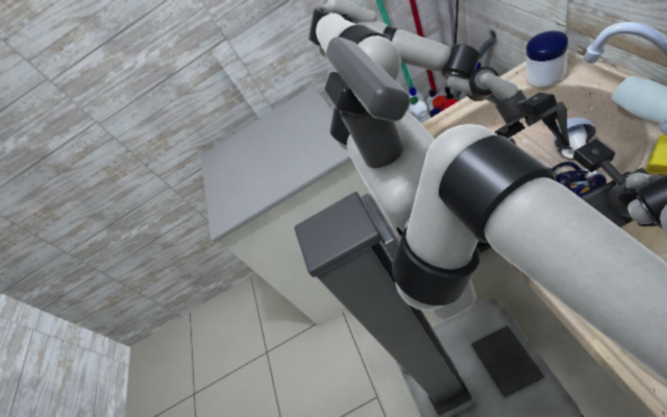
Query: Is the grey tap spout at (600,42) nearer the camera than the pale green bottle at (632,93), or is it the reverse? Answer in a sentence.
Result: Between the grey tap spout at (600,42) and the pale green bottle at (632,93), the lens is nearest to the grey tap spout.
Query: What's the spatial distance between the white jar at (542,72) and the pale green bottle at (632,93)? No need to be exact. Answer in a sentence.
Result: The real-world distance between the white jar at (542,72) and the pale green bottle at (632,93) is approximately 0.2 m.
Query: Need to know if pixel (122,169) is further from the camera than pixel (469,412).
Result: Yes
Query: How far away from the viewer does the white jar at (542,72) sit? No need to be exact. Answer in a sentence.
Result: Looking through the camera, the white jar at (542,72) is about 1.0 m away.
